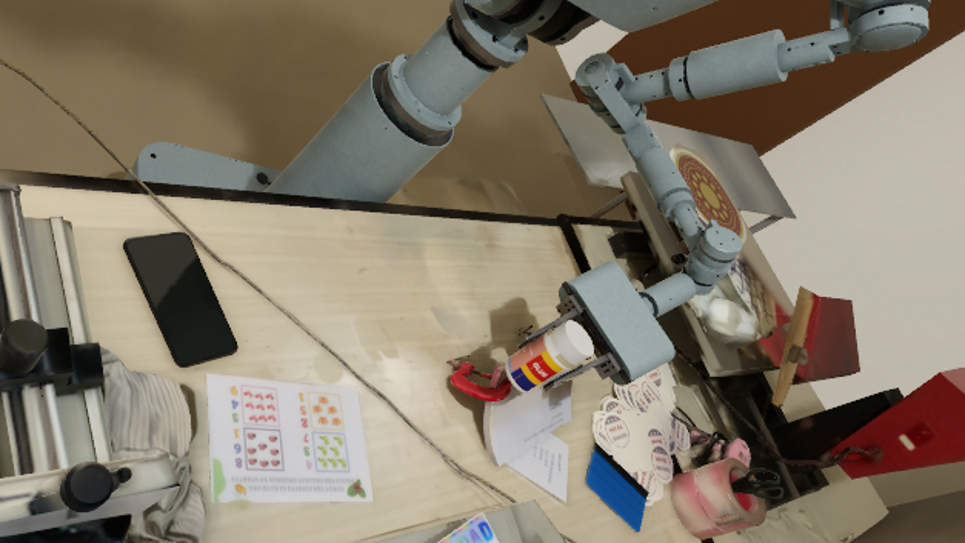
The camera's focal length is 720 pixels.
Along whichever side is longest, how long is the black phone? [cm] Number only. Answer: 17.0
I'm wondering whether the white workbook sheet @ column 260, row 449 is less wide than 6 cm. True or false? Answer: False.
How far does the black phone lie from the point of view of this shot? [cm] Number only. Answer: 86.8
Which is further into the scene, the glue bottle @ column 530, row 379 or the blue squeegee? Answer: blue squeegee
